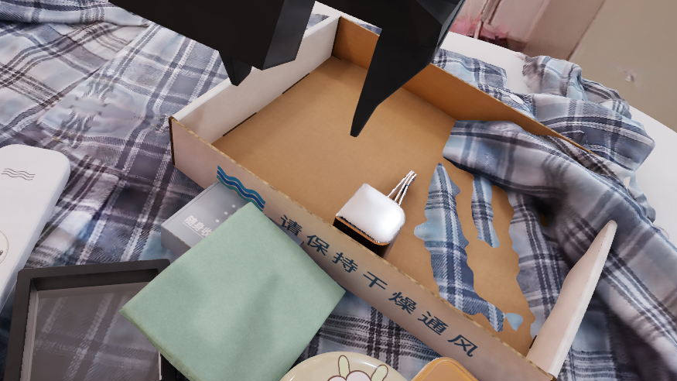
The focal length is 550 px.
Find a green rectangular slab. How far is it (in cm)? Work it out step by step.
Position in the image: (241, 339)
Edge pixels: (183, 254), (294, 362)
Size in the image = √((294 - 183)² + (362 - 254)²) = 155 px
Actual size ≈ 7.2 cm
Depth = focal length · actual size / size in the image = 550 · 7.2 / 155 = 25.5 cm
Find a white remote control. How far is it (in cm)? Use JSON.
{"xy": [25, 179], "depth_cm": 30.8}
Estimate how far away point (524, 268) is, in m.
0.35
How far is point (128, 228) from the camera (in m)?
0.32
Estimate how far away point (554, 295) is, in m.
0.34
